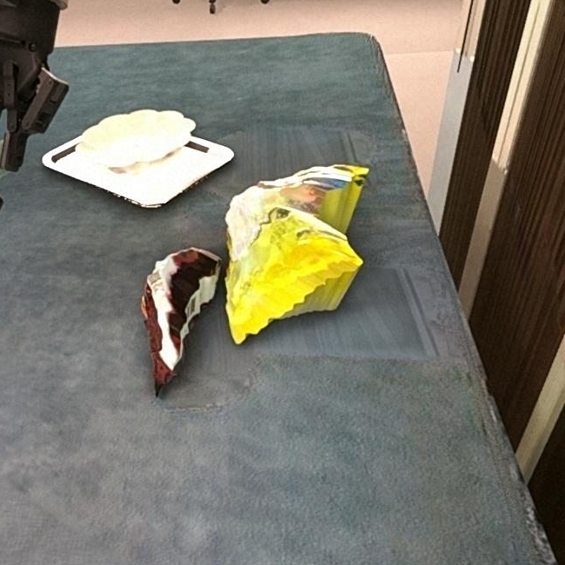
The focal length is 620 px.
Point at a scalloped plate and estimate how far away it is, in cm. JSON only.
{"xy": [122, 131], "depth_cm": 97.9}
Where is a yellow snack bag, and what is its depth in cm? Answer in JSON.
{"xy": [279, 244], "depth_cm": 63.2}
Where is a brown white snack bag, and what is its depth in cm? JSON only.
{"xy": [166, 305], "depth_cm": 60.9}
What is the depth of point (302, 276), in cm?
60.2
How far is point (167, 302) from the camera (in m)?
0.610
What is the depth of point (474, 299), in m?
1.176
